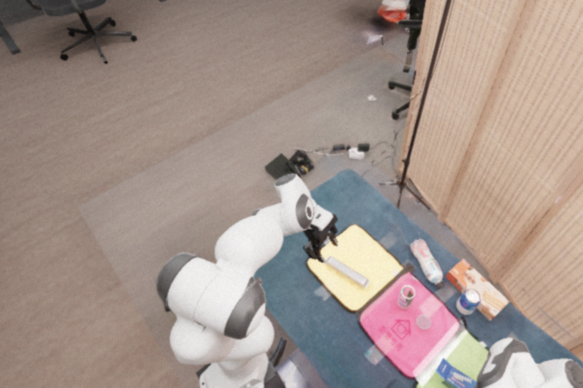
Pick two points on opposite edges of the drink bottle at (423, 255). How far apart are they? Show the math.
Actual span ≈ 18.4 cm
Endpoints: (415, 240), (438, 282)
Span in pixels = √((438 - 415)² + (282 - 240)²) = 48 px
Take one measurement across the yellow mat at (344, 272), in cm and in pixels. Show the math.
Actual span ≈ 39.8 cm
Endpoints: (316, 294), (393, 236)
Span in pixels = √((393 - 316)² + (294 - 236)²) = 96 px
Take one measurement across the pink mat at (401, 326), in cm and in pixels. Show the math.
Actual span ≈ 35.2 cm
Endpoints: (371, 363), (431, 290)
Span in pixels = √((431 - 371)² + (363 - 290)²) = 94 px
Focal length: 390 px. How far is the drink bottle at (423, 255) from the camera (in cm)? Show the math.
Distance from the camera = focal length × actual span / span in pixels = 390 × 18.4 / 48 = 149.5 cm
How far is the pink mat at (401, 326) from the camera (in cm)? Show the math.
Distance from the camera = focal length × actual span / span in pixels = 390 × 35.2 / 94 = 146.0 cm
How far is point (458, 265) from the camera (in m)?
1.488
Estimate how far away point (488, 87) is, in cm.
165.6
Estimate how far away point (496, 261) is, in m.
2.177
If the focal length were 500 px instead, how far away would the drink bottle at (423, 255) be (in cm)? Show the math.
Distance from the camera = focal length × actual span / span in pixels = 500 × 18.4 / 48 = 191.7 cm
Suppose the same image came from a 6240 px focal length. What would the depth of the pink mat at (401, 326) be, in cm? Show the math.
Distance from the camera = focal length × actual span / span in pixels = 6240 × 35.2 / 94 = 2336.7 cm
